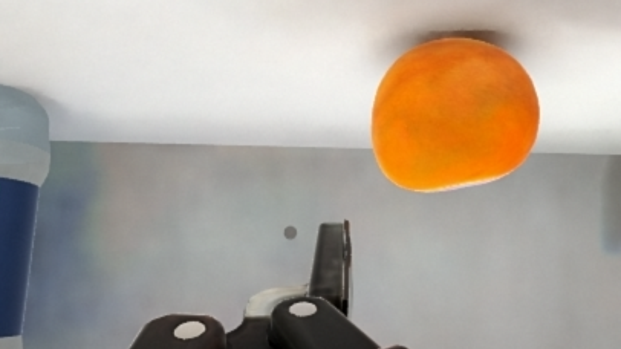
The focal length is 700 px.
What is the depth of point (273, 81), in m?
0.287
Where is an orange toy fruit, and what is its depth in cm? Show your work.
Location: (435, 112)
Edges: (371, 122), (539, 105)
Size in pixels = √((539 − 371)² + (122 − 105)²) = 169 px
Physical size ≈ 5.2 cm
Distance from the camera = focal length × physical size / size in pixels = 700 × 5.2 / 169 = 21.5 cm
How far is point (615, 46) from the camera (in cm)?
24.4
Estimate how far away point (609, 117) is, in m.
0.339
